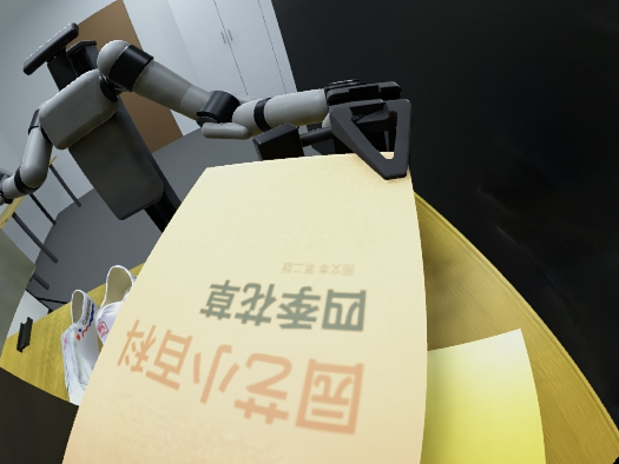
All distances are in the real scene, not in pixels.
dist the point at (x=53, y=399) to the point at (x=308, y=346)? around 8.3 inches
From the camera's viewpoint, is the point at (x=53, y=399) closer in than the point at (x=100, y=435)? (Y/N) N
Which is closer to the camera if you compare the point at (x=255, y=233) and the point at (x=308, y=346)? the point at (x=308, y=346)
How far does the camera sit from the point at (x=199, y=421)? around 3.4 inches
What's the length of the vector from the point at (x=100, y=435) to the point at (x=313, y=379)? around 4.5 inches
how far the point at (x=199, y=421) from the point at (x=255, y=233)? around 4.1 inches
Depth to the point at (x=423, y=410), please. around 3.0 inches
